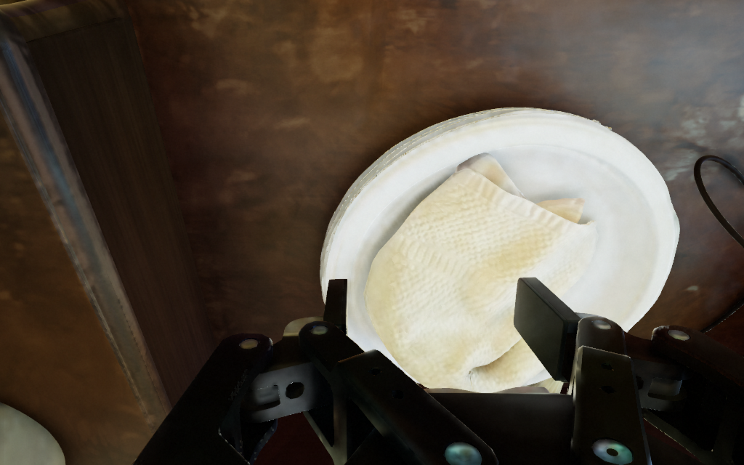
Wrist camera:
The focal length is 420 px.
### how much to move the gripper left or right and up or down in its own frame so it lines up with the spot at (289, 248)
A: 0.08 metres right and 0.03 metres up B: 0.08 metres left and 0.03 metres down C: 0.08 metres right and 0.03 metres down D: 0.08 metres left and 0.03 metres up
B

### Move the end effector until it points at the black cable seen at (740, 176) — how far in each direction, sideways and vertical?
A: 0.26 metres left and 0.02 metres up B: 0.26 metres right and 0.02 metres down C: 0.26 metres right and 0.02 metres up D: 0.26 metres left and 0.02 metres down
C

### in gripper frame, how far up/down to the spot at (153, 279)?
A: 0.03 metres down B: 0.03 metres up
A

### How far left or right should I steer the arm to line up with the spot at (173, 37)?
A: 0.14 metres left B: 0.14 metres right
A

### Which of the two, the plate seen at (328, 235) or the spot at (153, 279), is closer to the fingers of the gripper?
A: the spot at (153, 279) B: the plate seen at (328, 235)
B

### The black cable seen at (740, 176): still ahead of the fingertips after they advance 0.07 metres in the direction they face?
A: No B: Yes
B

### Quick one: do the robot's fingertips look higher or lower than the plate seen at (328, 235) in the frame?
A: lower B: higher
A

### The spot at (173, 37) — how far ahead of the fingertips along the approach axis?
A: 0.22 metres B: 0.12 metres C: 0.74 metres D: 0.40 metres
B

